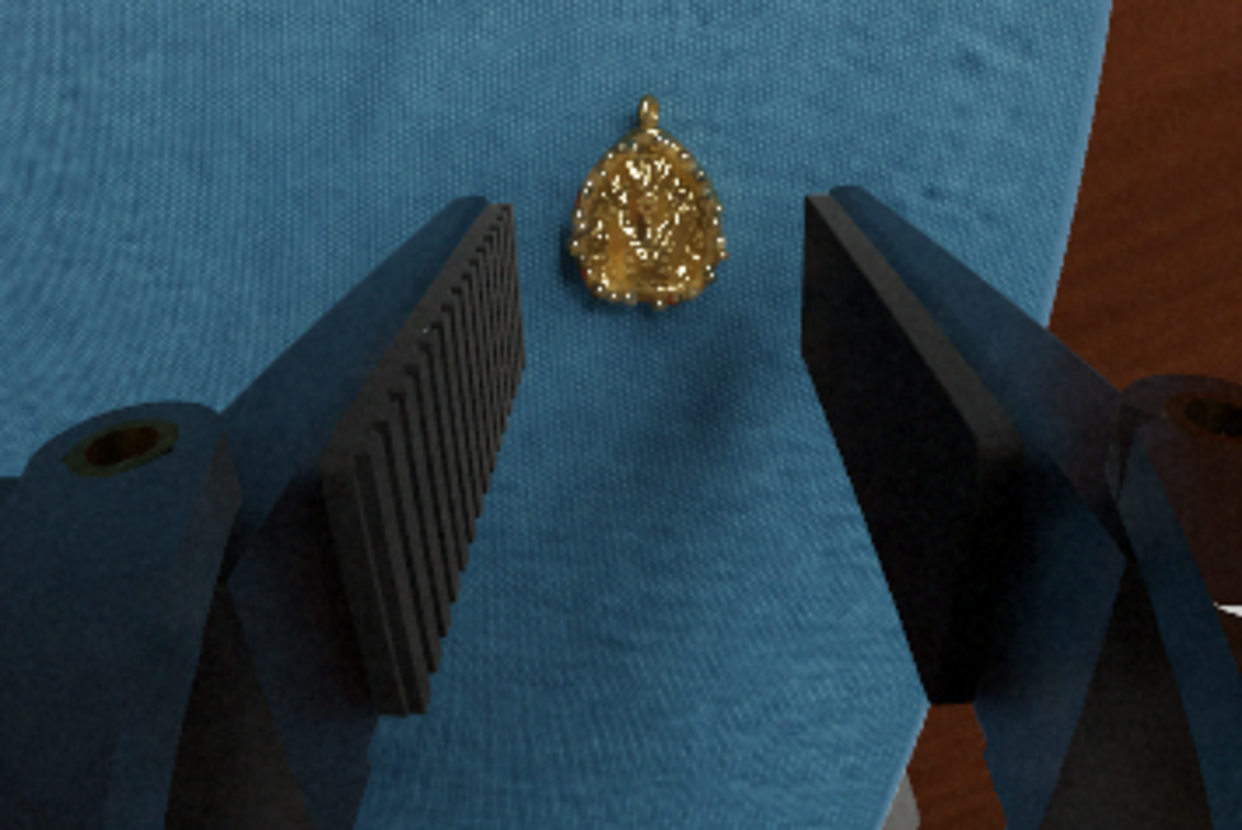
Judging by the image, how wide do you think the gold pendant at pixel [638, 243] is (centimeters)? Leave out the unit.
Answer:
2
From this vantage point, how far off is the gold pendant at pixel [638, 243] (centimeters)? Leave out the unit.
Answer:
12
